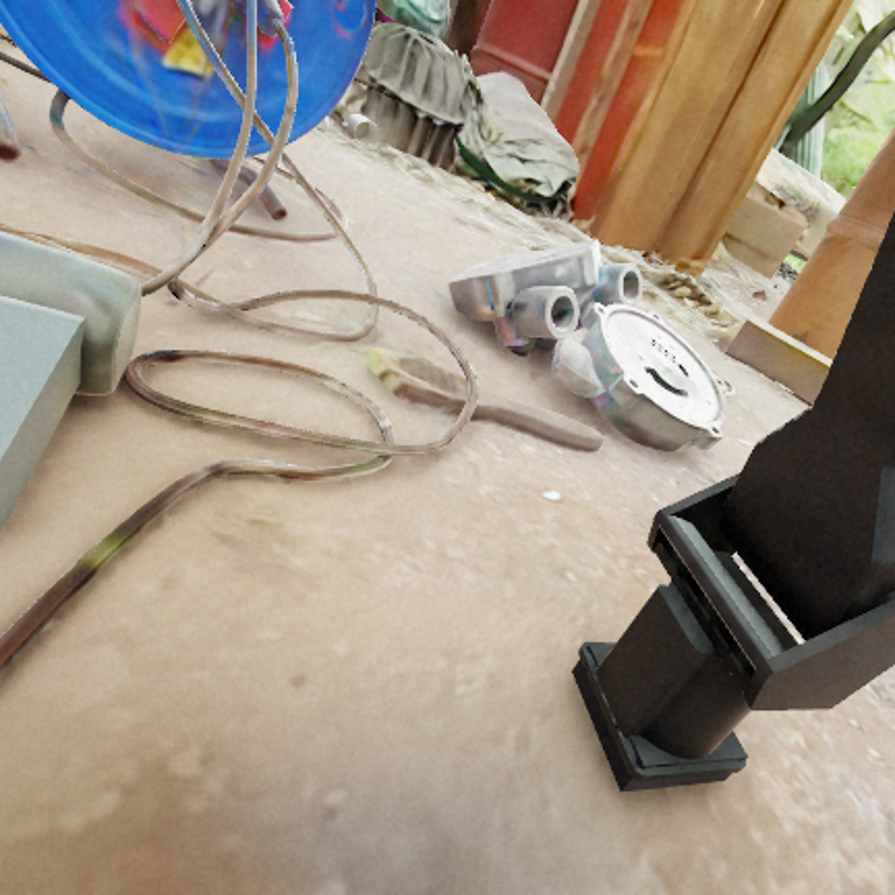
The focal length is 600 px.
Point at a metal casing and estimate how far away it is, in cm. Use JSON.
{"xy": [537, 293], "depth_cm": 57.5}
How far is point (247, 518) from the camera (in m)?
0.287
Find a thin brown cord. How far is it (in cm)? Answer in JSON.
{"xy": [15, 639], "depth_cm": 19.2}
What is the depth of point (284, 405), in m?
0.379
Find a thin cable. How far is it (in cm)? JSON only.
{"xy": [301, 332], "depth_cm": 45.8}
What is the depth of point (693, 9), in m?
1.424
